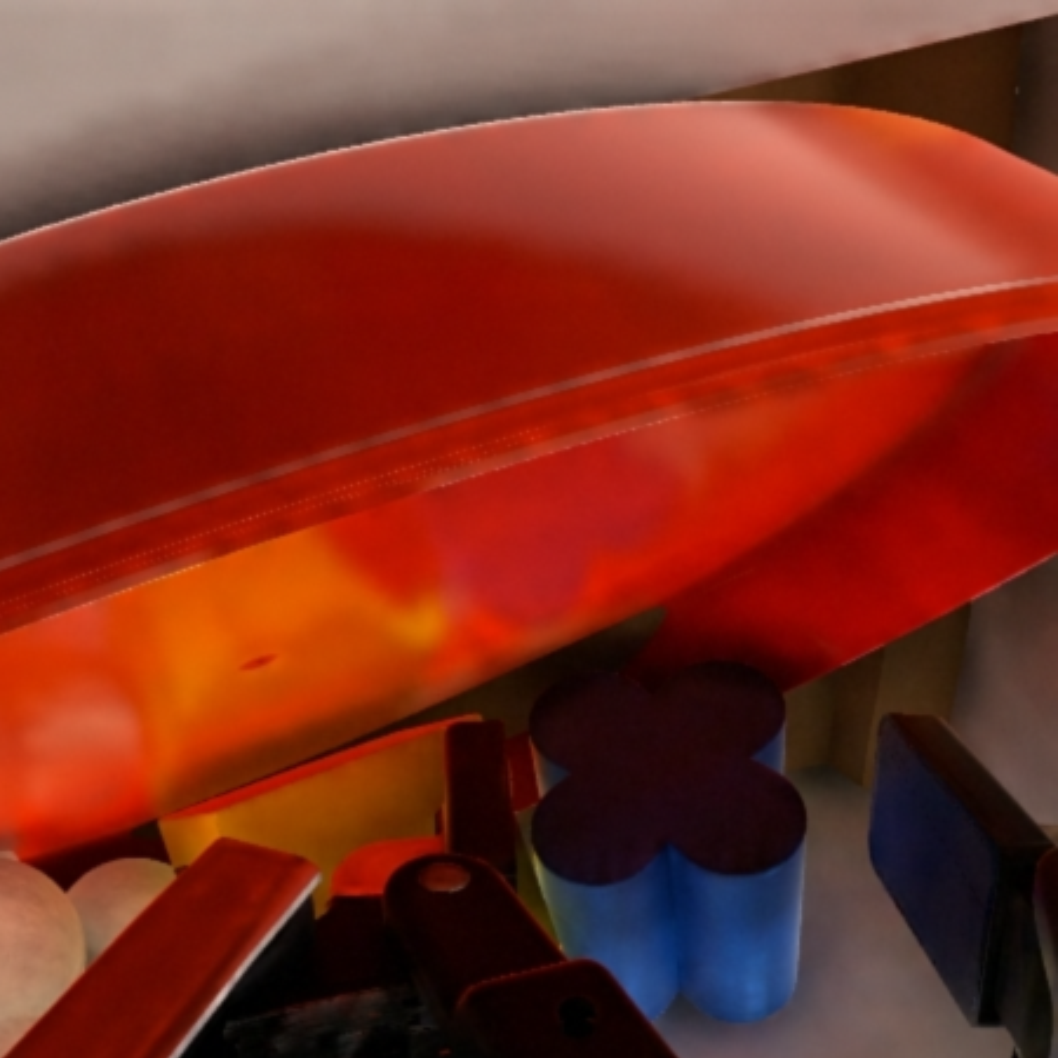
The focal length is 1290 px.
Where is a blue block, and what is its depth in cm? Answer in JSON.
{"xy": [645, 849], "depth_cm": 16.9}
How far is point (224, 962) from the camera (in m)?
0.103
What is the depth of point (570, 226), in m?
0.052
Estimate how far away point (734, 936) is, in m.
0.175
